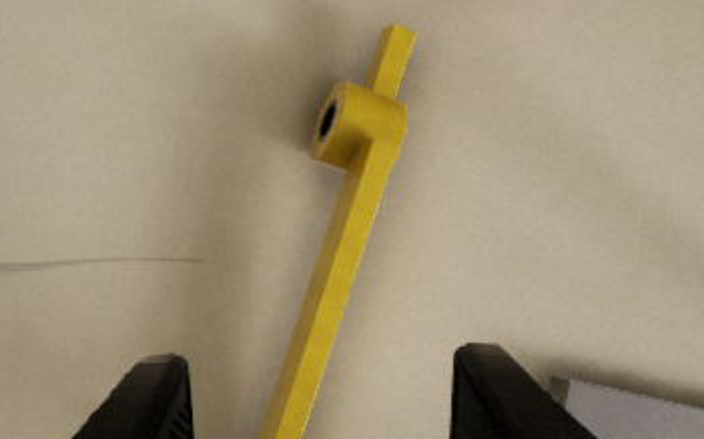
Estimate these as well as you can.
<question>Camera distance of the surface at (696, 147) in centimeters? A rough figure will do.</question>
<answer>26 cm</answer>
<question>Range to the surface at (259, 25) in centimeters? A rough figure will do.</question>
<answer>22 cm</answer>
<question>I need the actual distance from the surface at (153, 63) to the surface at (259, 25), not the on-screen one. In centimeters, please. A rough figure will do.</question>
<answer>3 cm</answer>
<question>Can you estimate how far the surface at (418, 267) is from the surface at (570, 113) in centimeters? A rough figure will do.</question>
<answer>6 cm</answer>
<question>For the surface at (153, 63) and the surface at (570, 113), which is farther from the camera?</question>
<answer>The surface at (570, 113)</answer>
